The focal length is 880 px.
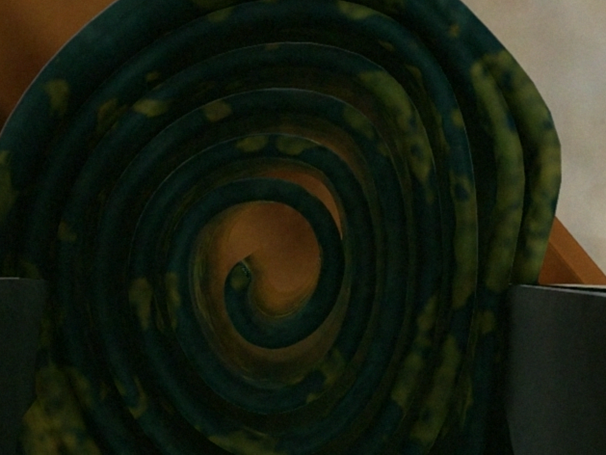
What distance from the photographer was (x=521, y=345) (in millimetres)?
108

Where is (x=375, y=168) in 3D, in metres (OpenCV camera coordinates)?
(0.010, -0.008, 0.118)

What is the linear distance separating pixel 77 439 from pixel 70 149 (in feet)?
0.123

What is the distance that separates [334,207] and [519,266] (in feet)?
0.378

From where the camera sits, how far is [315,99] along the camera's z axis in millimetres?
118

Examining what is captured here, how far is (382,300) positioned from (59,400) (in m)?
0.044

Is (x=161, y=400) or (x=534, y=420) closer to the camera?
(x=534, y=420)

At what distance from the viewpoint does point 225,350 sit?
0.435ft

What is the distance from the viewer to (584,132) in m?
0.231

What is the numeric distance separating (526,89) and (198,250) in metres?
0.053

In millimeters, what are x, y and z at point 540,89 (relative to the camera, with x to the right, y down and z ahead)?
(63, -36, 231)

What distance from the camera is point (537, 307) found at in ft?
0.328

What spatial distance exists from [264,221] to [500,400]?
11.5 centimetres

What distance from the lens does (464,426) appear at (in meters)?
0.117

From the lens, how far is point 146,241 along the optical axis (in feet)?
0.394

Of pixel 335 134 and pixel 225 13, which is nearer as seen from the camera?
pixel 225 13

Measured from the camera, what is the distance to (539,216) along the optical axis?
113 mm

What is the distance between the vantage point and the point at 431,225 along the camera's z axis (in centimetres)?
11.6

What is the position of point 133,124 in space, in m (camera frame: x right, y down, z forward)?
(-0.023, -0.014, 0.117)

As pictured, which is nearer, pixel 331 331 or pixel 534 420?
pixel 534 420

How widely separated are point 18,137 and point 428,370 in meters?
0.063
